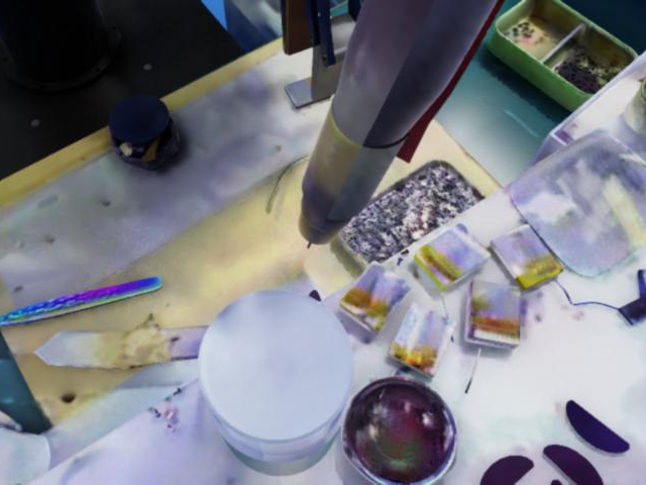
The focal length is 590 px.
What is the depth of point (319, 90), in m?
0.401
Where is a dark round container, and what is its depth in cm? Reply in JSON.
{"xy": [387, 429], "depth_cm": 25.6}
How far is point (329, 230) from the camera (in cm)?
32.3
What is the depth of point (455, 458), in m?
0.245
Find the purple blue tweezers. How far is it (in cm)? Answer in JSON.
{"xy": [106, 293], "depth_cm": 37.4}
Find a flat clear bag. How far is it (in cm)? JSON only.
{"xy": [580, 180], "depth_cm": 30.5}
